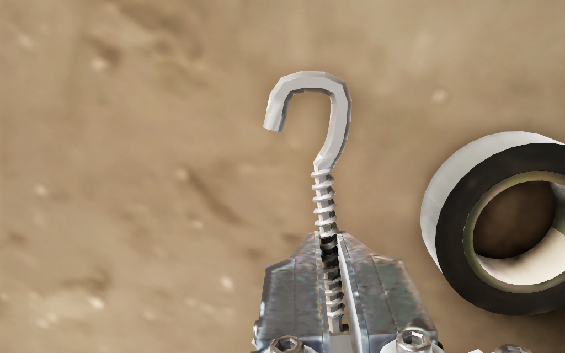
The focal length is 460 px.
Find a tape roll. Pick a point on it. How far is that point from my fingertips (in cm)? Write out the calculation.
Where the fingertips would meet: pixel (327, 237), depth ≈ 13.8 cm
Tape roll: pixel (509, 293), depth ≈ 14.9 cm
Forward = object depth - fingertip depth = 14.9 - 13.8 = 1.1 cm
Right of the fingertips ≈ 6.0 cm
Down from the fingertips ≈ 1.9 cm
Straight-line distance = √(forward² + right² + down²) = √(1.1² + 6.0² + 1.9²) = 6.4 cm
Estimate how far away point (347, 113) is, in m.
0.12
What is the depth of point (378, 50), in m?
0.15
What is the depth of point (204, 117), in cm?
15.5
